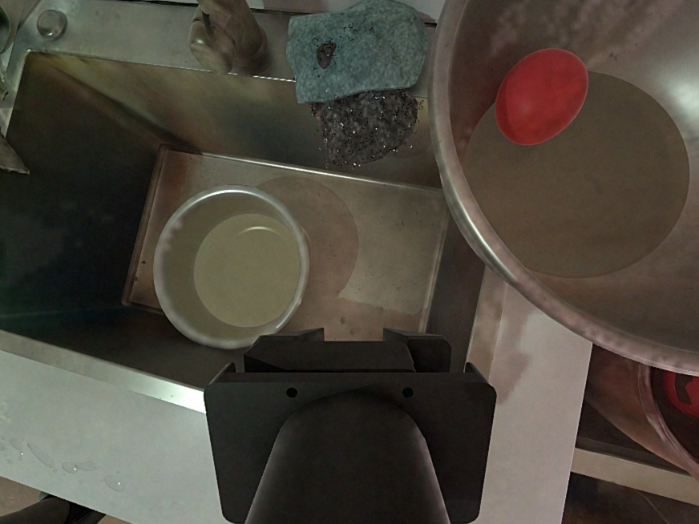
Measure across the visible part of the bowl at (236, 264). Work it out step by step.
Physical size ~ 25.5 cm
Edge pixels: (160, 304), (302, 228)
Size in the image = sqrt((302 - 160)**2 + (304 - 228)**2) = 161 px
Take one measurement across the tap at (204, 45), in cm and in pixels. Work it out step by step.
Physical size ~ 3.8 cm
Edge pixels: (192, 54), (223, 33)
Size in the image = sqrt((223 - 192)**2 + (54 - 33)**2) = 37 px
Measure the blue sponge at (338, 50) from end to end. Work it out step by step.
Physical size ~ 13.8 cm
Edge pixels: (287, 60), (428, 35)
Size in the image = sqrt((428 - 287)**2 + (60 - 35)**2) = 143 px
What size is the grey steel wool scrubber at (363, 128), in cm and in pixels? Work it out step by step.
Physical size ~ 10.4 cm
Edge pixels: (322, 138), (417, 117)
Size in the image = sqrt((417 - 322)**2 + (138 - 117)**2) = 97 px
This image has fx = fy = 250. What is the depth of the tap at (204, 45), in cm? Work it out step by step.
Distance from the camera = focal length * physical size / size in the image = 250 * 3.8 / 37 = 25.7 cm
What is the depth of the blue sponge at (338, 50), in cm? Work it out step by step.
Distance from the camera = focal length * physical size / size in the image = 250 * 13.8 / 143 = 24.1 cm
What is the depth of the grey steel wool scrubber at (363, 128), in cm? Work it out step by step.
Distance from the camera = focal length * physical size / size in the image = 250 * 10.4 / 97 = 26.8 cm
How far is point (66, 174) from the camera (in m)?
0.39
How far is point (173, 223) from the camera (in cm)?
40.1
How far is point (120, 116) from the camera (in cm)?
43.3
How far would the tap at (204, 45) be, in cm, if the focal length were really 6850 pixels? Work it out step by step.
Distance from the camera = focal length * physical size / size in the image = 6850 * 3.8 / 37 = 703.5 cm
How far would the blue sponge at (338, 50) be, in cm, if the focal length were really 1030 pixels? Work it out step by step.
Distance from the camera = focal length * physical size / size in the image = 1030 * 13.8 / 143 = 99.4 cm
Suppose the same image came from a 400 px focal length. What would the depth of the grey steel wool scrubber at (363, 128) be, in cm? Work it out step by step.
Distance from the camera = focal length * physical size / size in the image = 400 * 10.4 / 97 = 42.9 cm
